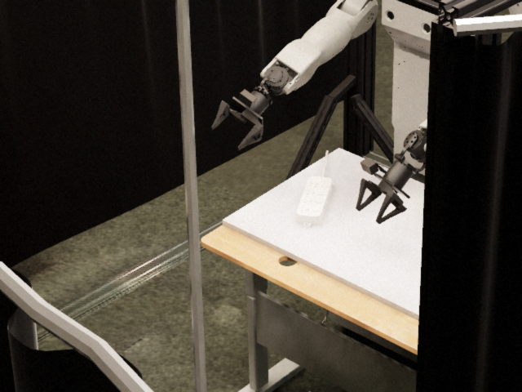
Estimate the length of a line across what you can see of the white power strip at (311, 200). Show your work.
True span ≈ 7.2 cm
Opposite edges: (301, 197), (326, 205)
Span in the image = sqrt((326 - 301)^2 + (205 - 197)^2) = 26 px
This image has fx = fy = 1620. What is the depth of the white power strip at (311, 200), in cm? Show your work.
Depth = focal length * true span / span in the image = 1620 * 7.2 / 26 = 448.6 cm
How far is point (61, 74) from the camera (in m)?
5.270
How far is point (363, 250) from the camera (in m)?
4.281
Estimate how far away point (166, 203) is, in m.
5.686
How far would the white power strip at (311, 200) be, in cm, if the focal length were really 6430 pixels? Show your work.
Depth = focal length * true span / span in the image = 6430 * 7.2 / 26 = 1780.6 cm
